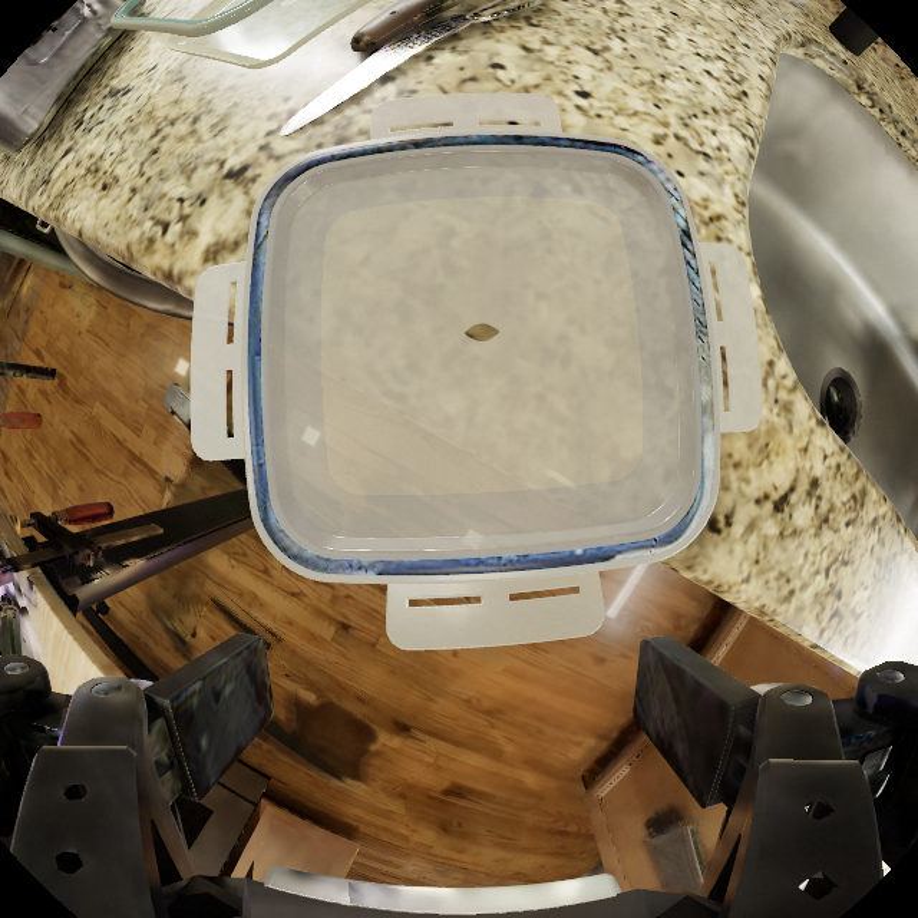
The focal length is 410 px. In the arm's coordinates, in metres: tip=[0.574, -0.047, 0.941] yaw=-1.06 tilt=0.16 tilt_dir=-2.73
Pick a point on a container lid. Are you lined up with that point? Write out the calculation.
Container lid: pixel (580, 455)
Going straight down, the gripper lands at: (464, 453)
Gap right in the image ≈ 0.044 m
Gap up in the image ≈ 0.050 m
Image right, in the arm's axes = (cos(yaw), sin(yaw)) = (cos(-1.06), sin(-1.06)) = (0.489, -0.872)
Image up, in the arm's axes = (-sin(yaw), cos(yaw)) = (0.872, 0.489)
Move = gap right · image right + gap up · image up = 0.044 · (0.489, -0.872) + 0.050 · (0.872, 0.489) = (0.065, -0.014) m
New position = tip + move = (0.574, -0.047) + (0.065, -0.014) = (0.639, -0.061) m
Distance to move = √(0.065² + (-0.014)²) = 0.066 m
Lined up (within 0.02 m)? 0.066 ≥ 0.02, so no
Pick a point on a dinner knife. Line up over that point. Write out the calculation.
Dinner knife: pixel (403, 45)
Going straight down, the gripper lands at: (464, 453)
Gap right in the image ≈ -0.027 m
Gap up in the image ≈ 0.252 m
Image right, in the arm's axes = (cos(yaw), sin(yaw)) = (cos(-1.06), sin(-1.06)) = (0.489, -0.872)
Image up, in the arm's axes = (-sin(yaw), cos(yaw)) = (0.872, 0.489)
Move = gap right · image right + gap up · image up = -0.027 · (0.489, -0.872) + 0.252 · (0.872, 0.489) = (0.207, 0.147) m
New position = tip + move = (0.574, -0.047) + (0.207, 0.147) = (0.781, 0.100) m
Distance to move = √(0.207² + 0.147²) = 0.254 m
Lined up already (within 0.02 m)? 0.254 ≥ 0.02, so no
